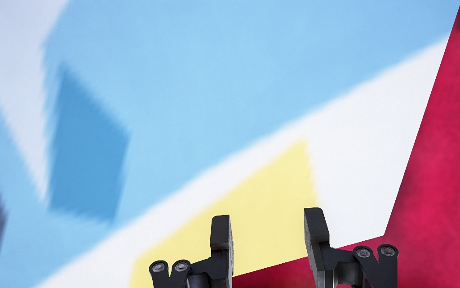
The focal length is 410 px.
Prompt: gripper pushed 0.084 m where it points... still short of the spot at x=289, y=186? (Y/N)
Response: N.

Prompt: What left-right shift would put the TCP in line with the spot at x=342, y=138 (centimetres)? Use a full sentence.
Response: With respect to the gripper tips, the lateral displacement of the spot at x=342, y=138 is 4.3 cm right.

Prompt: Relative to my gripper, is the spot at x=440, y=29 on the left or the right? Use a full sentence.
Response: In this image, the spot at x=440, y=29 sits on the gripper's right.

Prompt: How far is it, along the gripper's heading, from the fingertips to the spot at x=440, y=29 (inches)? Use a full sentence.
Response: In the gripper's forward direction, the gap from the tips to the spot at x=440, y=29 measures 3.0 in.

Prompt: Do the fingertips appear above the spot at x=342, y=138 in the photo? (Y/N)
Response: N.

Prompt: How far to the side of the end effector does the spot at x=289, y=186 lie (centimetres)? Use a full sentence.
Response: Taken left-right from the claw, the spot at x=289, y=186 is located 1.5 cm right.

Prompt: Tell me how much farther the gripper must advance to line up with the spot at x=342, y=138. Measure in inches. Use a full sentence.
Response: Only counting the approach direction, the spot at x=342, y=138 is forward of the fingertip plane by 2.2 in.

